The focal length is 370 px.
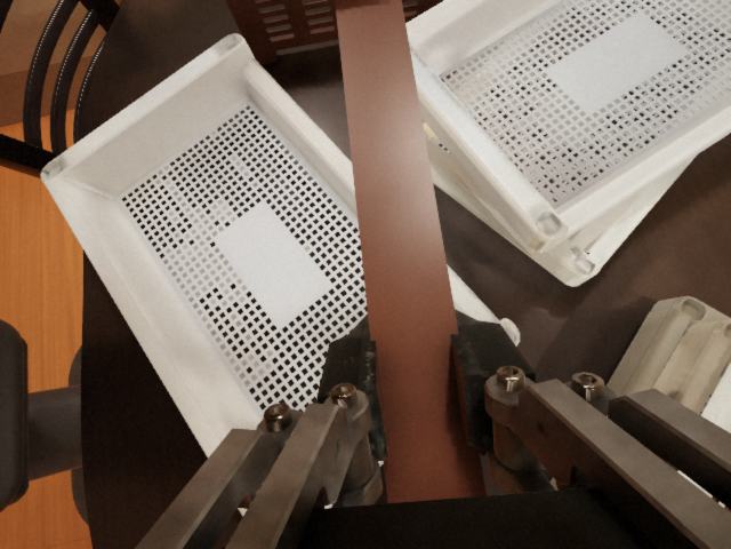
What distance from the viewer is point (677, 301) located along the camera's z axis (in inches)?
15.28

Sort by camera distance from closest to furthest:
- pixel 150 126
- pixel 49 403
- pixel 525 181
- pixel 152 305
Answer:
pixel 525 181 < pixel 152 305 < pixel 150 126 < pixel 49 403

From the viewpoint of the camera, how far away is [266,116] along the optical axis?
513 mm

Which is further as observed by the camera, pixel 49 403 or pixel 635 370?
pixel 49 403

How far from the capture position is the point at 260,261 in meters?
0.464

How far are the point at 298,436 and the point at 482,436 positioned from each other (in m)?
0.048

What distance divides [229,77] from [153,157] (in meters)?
0.148

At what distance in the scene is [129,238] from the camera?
46.8 cm

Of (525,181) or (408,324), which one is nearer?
(408,324)

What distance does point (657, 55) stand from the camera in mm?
459

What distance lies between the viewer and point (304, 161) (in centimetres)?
49.4

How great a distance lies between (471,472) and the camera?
3.59 inches

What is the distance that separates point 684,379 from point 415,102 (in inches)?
14.71

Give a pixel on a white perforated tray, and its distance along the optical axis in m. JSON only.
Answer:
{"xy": [197, 97], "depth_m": 0.482}

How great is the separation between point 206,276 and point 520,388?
0.459m

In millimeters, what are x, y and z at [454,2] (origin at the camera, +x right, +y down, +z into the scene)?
(102, -314, 427)

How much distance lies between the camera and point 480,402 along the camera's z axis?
0.083m

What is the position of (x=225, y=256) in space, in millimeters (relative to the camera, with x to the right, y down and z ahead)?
(-178, -23, 470)
